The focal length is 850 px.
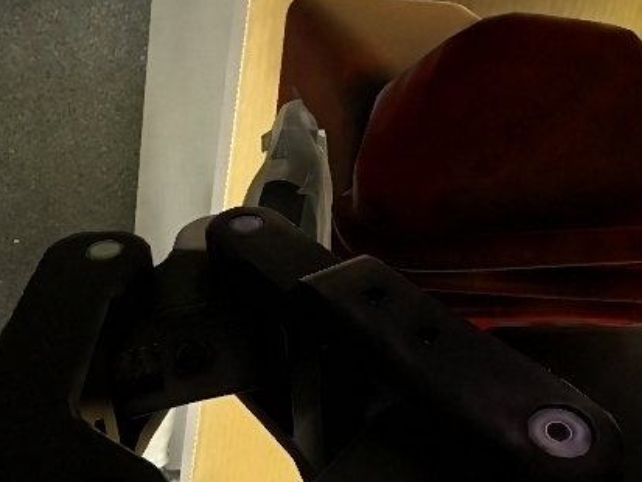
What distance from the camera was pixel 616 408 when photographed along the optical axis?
86mm

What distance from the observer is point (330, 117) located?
190 millimetres

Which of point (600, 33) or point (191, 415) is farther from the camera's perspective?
point (191, 415)

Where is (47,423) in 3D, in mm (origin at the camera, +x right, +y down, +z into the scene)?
(-27, 18, 86)

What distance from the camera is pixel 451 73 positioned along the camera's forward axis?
120 mm

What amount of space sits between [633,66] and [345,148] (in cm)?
7.1

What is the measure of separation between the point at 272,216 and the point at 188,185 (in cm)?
51.2

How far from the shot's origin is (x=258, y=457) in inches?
15.62

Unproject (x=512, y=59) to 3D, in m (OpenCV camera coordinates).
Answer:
(0.027, -0.026, 0.119)

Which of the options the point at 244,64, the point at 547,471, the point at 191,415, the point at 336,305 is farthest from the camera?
the point at 191,415

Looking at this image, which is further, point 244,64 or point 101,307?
point 244,64

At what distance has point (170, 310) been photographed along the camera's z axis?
4.36 inches

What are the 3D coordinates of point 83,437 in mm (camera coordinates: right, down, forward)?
(-23, 19, 84)

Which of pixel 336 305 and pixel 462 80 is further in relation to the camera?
pixel 462 80

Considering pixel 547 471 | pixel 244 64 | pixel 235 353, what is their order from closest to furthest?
1. pixel 547 471
2. pixel 235 353
3. pixel 244 64

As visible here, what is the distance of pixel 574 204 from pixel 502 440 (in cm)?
6.7

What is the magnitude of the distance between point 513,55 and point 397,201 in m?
0.028

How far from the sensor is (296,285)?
0.099m

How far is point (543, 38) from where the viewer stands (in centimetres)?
11.8

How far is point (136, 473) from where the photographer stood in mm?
79

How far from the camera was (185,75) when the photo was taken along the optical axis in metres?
0.668

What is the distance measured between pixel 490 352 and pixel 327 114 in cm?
11.6
